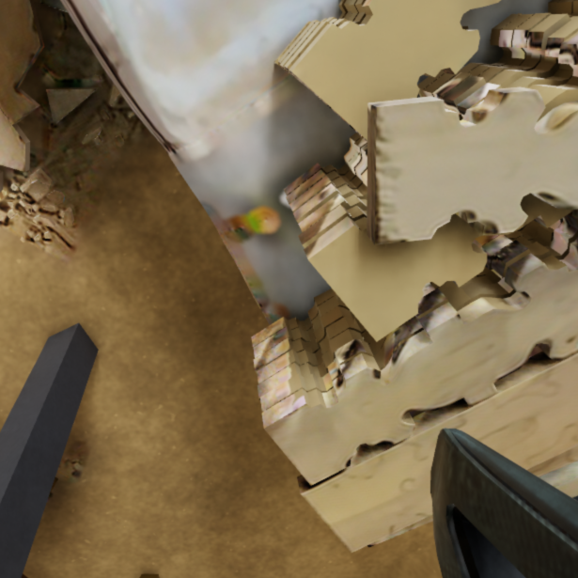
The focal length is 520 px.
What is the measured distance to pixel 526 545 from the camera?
0.073m

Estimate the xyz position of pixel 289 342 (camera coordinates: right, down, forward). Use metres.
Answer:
(-0.001, 0.036, 0.368)

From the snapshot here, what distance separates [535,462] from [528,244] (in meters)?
0.139

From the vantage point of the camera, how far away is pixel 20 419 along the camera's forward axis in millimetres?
455

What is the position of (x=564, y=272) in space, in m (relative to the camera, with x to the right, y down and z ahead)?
(0.141, -0.010, 0.296)

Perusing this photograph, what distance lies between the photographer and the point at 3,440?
1.434 ft

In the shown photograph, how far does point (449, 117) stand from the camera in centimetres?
23.3

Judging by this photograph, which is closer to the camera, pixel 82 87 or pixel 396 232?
pixel 396 232

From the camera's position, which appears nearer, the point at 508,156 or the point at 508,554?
the point at 508,554

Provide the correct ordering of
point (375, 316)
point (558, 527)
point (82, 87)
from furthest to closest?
point (82, 87)
point (375, 316)
point (558, 527)

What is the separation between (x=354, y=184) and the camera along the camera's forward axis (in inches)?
12.51

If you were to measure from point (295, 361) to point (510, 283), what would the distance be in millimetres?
134

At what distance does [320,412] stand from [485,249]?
0.136 metres

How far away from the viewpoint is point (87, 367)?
0.564m

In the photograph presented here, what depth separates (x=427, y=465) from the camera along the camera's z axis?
1.140ft

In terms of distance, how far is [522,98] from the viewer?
9.20 inches

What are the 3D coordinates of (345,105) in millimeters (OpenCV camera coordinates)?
(28, -95, 270)

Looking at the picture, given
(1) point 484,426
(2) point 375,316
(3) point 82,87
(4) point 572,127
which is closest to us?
(4) point 572,127

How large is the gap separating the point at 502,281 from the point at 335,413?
12.3 centimetres

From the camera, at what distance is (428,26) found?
258mm

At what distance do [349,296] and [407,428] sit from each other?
0.100 meters

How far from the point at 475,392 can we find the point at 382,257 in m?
0.108

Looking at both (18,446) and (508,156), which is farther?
(18,446)
